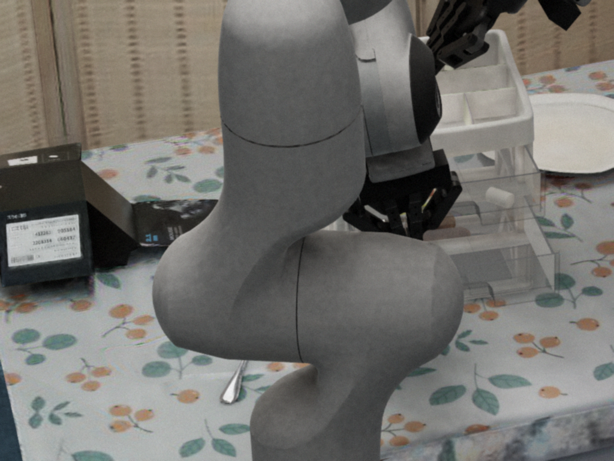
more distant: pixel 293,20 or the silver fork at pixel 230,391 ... the silver fork at pixel 230,391
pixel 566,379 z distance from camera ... 8 feet
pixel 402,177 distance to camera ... 7 feet
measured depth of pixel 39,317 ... 8 feet
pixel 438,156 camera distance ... 7 feet
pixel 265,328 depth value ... 6 feet
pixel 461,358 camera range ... 8 feet
